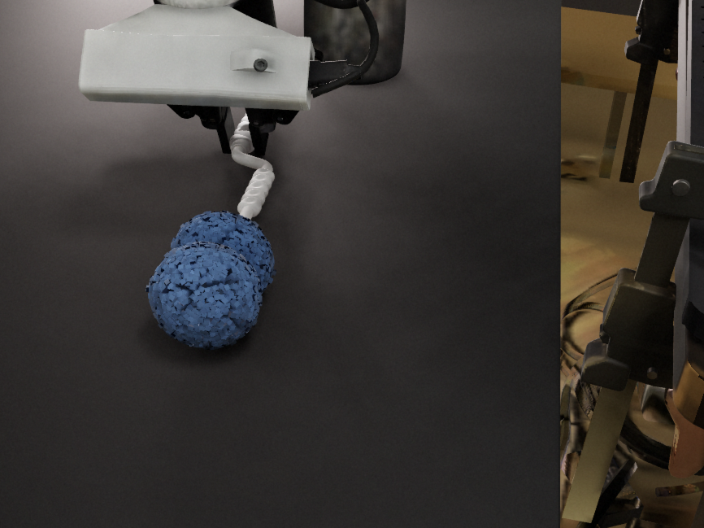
**Question:** Check: the spot at pixel (x=341, y=269) nearer than 1000 millimetres to camera?
**Answer:** Yes.

**Question:** Is the spot at pixel (x=474, y=480) nearer the camera than the spot at pixel (x=418, y=106), or is it the reverse?
**Answer:** The spot at pixel (x=474, y=480).

**Question:** I need the actual distance from the spot at pixel (x=418, y=106) to the brush near (x=206, y=263), not the on-screen one. Spell it out.
**Answer:** Three hundred seventy-seven millimetres.

**Question:** Tell me how far into the scene the brush near (x=206, y=263) sits, measured from the camera. Spell it out.
**Answer:** Four hundred eighty-four millimetres.

**Question:** What's the straight distance from the spot at pixel (x=1, y=75) over to the spot at pixel (x=149, y=170)? Spell it out.
**Answer:** Two hundred forty-four millimetres.

**Question:** distance camera the spot at pixel (x=190, y=292)
Spell it out.
**Answer:** Four hundred eighty-six millimetres.

**Question:** Depth estimate for the spot at pixel (x=344, y=199), please. Spell it out.
**Answer:** Six hundred sixty-nine millimetres.

**Question:** How much distance lies between the spot at pixel (x=344, y=199) and the spot at pixel (x=190, y=292), point to point? Spell it out.
**Answer:** Two hundred ten millimetres.

